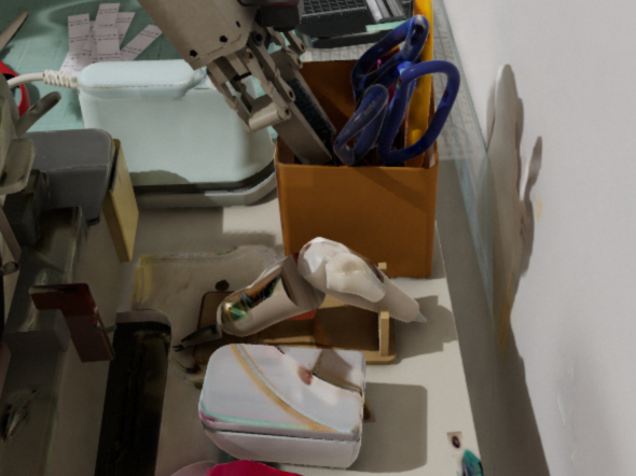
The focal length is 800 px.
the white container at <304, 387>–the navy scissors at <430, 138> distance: 19 centimeters
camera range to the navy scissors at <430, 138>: 55 centimeters
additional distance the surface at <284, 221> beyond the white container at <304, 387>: 9 centimeters
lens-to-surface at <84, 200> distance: 58 centimeters
